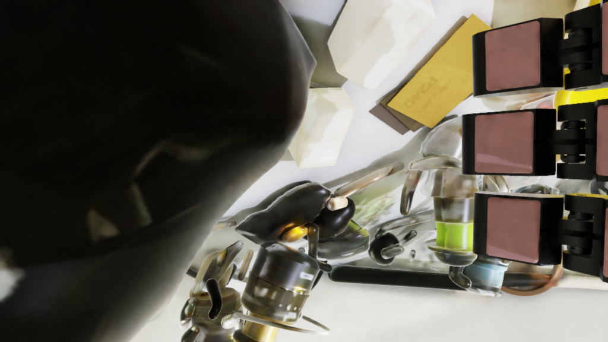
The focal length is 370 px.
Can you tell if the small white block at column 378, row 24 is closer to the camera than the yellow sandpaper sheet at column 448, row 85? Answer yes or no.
Yes.
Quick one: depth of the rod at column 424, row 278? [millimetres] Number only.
479
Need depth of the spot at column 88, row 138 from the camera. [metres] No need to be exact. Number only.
0.12
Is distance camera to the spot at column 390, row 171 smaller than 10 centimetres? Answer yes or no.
No.
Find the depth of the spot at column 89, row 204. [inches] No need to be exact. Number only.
5
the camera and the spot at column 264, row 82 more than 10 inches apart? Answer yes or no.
No.
